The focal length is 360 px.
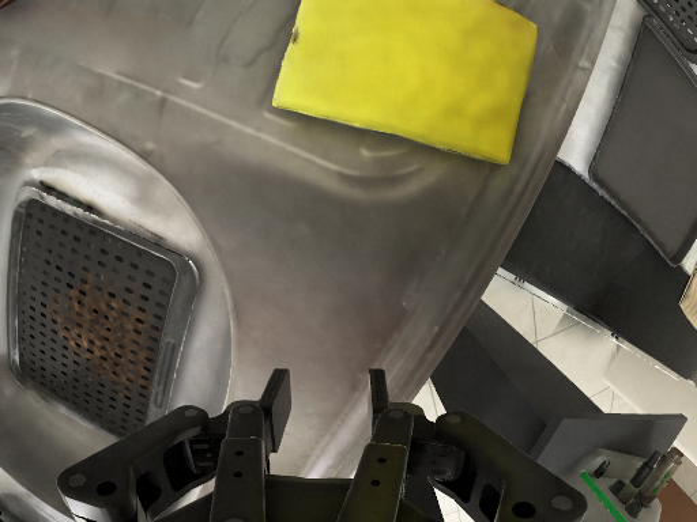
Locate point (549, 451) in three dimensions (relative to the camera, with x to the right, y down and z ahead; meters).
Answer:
(0.165, 0.158, 0.235)

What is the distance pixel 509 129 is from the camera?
16.1 cm

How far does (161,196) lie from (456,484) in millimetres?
304

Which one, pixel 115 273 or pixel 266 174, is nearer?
pixel 266 174

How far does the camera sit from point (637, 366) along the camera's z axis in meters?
1.144

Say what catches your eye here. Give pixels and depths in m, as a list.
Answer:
- perforated tray (168, 364): 0.317 m

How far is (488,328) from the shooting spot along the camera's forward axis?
57.2 cm

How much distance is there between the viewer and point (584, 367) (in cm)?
129.4

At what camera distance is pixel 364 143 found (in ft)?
0.590

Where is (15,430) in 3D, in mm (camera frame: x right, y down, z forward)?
(-429, 219, 285)

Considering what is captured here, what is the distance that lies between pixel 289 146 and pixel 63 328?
13.46 inches

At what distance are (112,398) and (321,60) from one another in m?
0.418

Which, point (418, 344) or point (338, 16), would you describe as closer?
point (338, 16)

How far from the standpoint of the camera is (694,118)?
30.3 cm

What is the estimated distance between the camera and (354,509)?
0.065 m

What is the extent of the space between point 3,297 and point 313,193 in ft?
1.369

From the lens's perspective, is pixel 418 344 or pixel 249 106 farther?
pixel 418 344

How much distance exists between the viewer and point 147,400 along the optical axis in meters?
0.336
